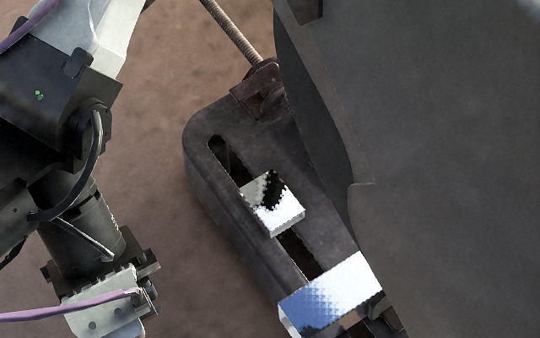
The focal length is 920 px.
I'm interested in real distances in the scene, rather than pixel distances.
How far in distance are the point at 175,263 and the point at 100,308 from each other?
0.686 feet

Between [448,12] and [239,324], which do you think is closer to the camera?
[448,12]

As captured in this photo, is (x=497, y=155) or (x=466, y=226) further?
(x=466, y=226)

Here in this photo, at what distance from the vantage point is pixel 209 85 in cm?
96.0

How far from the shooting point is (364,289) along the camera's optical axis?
0.72 m

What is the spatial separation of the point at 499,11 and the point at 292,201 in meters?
0.55

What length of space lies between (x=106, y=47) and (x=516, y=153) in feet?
1.35

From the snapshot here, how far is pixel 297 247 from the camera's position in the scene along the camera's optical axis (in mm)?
864

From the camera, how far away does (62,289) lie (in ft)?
2.33

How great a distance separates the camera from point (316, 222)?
31.38 inches

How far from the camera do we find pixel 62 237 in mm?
702

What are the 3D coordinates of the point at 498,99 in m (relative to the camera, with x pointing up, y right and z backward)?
(0.021, 0.069, -0.276)

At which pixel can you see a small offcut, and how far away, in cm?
(270, 197), 79.5 cm

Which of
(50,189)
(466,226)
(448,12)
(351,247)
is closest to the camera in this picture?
(448,12)

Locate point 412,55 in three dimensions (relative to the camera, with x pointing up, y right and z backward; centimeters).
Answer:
(3.9, 4.8, -31.3)

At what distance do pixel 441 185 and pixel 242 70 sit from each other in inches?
25.03

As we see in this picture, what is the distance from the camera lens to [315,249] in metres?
0.79

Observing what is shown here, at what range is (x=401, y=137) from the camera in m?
0.36
